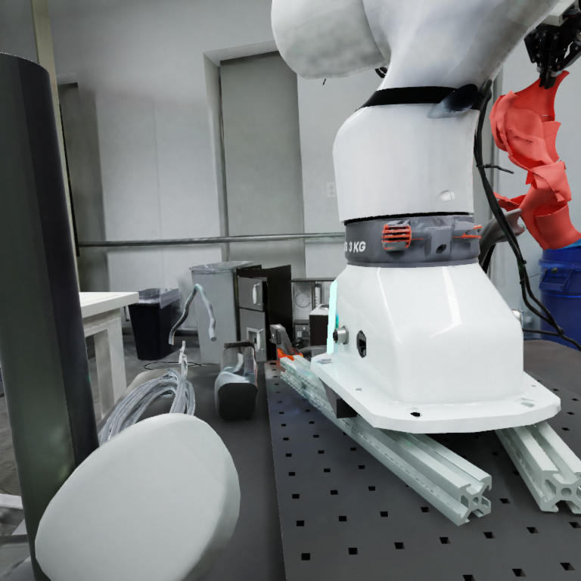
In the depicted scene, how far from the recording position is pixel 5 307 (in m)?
0.175

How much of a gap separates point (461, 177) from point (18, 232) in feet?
1.030

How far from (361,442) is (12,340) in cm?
25.0

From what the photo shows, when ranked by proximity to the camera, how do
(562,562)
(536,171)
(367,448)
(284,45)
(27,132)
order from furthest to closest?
(536,171), (284,45), (367,448), (562,562), (27,132)

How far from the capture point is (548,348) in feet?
1.928

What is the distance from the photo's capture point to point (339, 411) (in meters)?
0.324

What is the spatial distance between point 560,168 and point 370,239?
72.1 centimetres

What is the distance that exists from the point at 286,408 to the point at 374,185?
0.224m

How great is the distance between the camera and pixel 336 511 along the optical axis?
0.249 metres

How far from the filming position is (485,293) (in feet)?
1.002

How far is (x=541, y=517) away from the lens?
0.773 ft

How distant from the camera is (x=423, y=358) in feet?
0.915

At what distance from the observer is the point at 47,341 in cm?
18.1

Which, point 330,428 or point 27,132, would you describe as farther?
point 330,428

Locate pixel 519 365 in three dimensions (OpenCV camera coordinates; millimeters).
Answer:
(163, 53, 289)

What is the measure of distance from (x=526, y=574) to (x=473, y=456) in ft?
0.349

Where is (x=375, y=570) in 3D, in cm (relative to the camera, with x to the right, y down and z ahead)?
(4.3, 14.0, 20.4)

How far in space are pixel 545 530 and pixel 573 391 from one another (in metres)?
0.274

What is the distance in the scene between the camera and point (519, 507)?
0.245 meters

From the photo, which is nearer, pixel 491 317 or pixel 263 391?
pixel 491 317

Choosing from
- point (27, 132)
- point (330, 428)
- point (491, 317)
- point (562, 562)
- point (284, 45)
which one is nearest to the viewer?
point (27, 132)

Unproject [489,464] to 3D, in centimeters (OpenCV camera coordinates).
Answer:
(14.1, 12.4, 29.0)

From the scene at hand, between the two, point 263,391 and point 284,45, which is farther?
point 263,391
